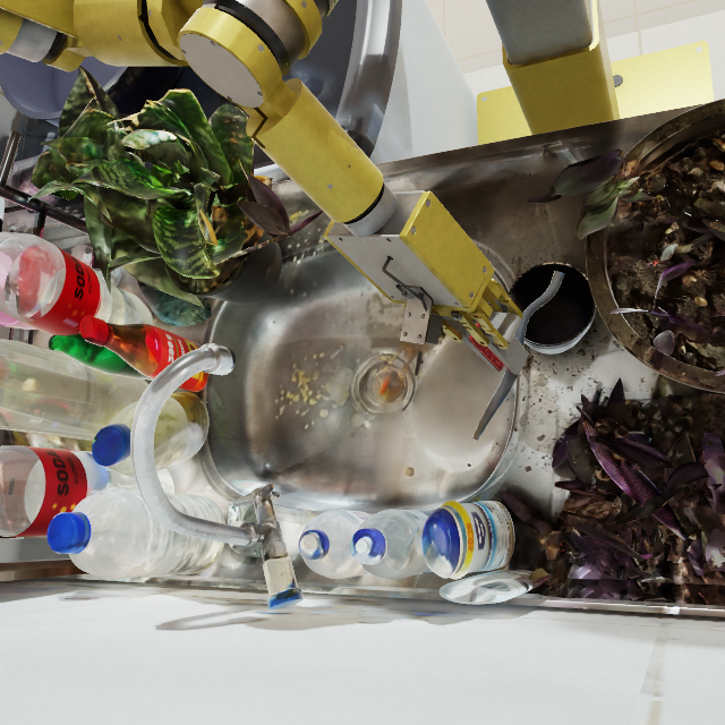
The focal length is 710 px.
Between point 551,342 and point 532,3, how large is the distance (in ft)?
1.61

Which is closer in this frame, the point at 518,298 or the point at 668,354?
the point at 668,354

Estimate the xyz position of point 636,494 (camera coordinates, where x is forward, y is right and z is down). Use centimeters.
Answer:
(70.2, 26.9, 13.0)

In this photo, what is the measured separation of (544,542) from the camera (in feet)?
2.53

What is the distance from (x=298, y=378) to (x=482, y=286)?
1.837 ft

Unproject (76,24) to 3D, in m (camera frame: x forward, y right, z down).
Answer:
(0.551, -0.221, -0.261)

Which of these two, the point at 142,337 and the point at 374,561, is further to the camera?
the point at 142,337

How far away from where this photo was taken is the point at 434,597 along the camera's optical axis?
0.76 meters

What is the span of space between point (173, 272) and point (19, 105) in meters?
0.50

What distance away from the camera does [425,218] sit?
1.615 feet

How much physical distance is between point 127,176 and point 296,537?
476 millimetres

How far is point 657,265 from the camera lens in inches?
25.65

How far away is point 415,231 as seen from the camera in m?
0.49

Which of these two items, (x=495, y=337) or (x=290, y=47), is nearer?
(x=290, y=47)

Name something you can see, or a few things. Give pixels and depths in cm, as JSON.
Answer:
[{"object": "white cleaner bottle", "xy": [471, 548], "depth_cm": 62.0}, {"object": "purple plants", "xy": [596, 219], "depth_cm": 65.0}, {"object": "green potted plant", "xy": [159, 232], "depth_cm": 79.6}, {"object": "chrome tap spout", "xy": [142, 463], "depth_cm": 50.7}]

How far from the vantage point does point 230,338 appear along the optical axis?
1.04 metres

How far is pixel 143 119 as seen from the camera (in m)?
0.83

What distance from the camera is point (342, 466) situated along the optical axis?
100.5 centimetres
